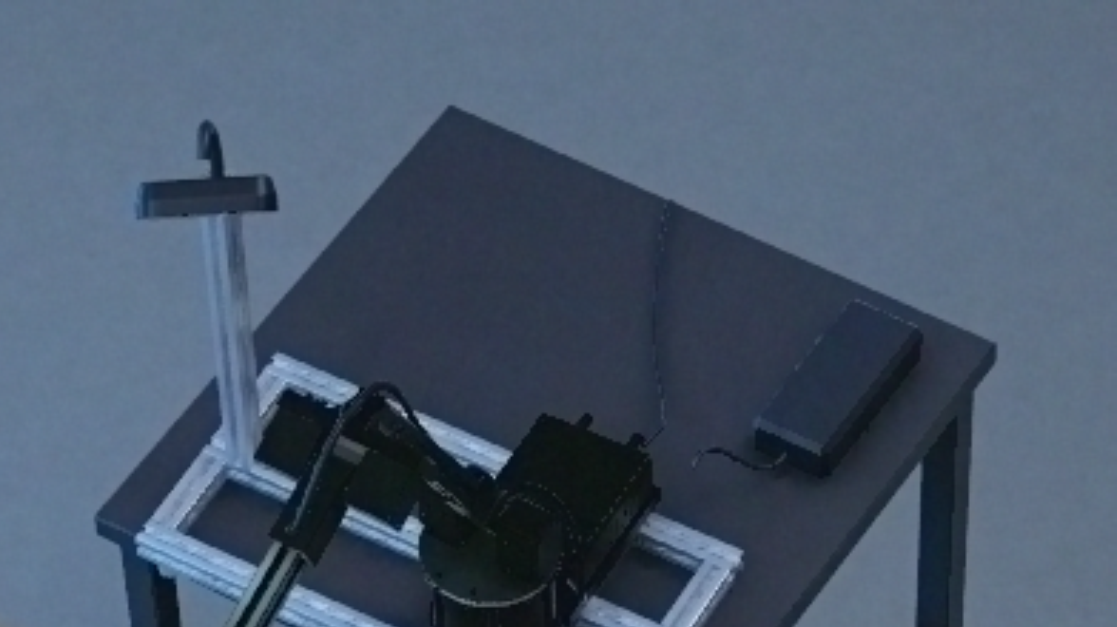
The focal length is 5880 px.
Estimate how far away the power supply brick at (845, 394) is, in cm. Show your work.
Real size ≈ 6.6 cm
Edge pixels: (800, 360), (874, 417)
Size in the image = √((874 − 800)² + (417 − 360)²) = 93 px
Distance = focal length × real size ÷ size in the image = 5880 × 6.6 ÷ 93 = 417.3 cm
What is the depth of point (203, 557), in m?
4.119
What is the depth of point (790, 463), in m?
4.162
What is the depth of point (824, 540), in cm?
412.7
